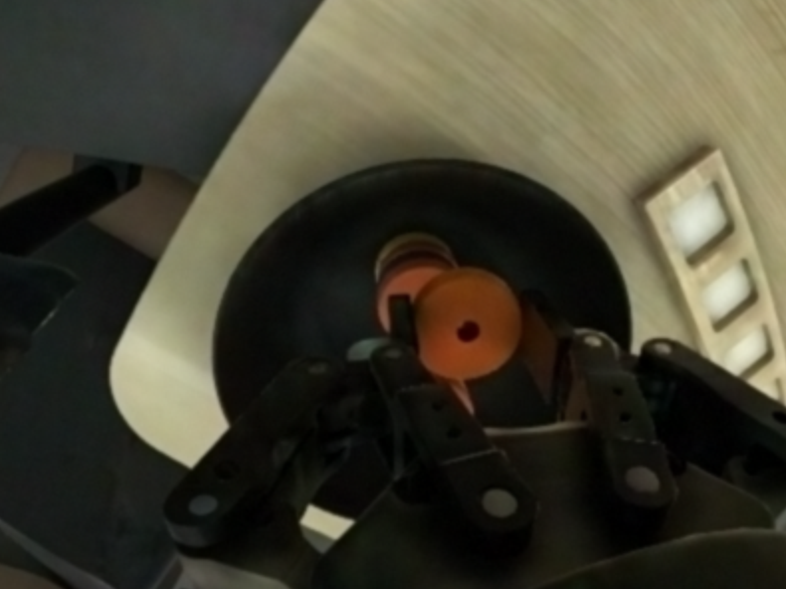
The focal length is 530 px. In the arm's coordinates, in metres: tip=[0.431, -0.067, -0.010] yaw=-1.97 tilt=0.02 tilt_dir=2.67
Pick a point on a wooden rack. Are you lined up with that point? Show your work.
Wooden rack: at (723, 279)
Spot straight below the gripper: (448, 280)
Gap right in the image ≈ 0.170 m
Gap up in the image ≈ -0.022 m
Image right, in the arm's axes = (cos(yaw), sin(yaw)) = (cos(-1.97), sin(-1.97)) = (-0.389, -0.921)
Image up, in the arm's axes = (-sin(yaw), cos(yaw)) = (0.921, -0.389)
Move = gap right · image right + gap up · image up = 0.170 · (-0.389, -0.921) + (-0.022) · (0.921, -0.389) = (-0.086, -0.148) m
Goal = tip + move = (0.431, -0.067) + (-0.086, -0.148) = (0.345, -0.215) m
Length of the move = √((-0.086)² + (-0.148)²) = 0.171 m
Lined up (within 0.02 m)? 0.171 ≥ 0.02, so no
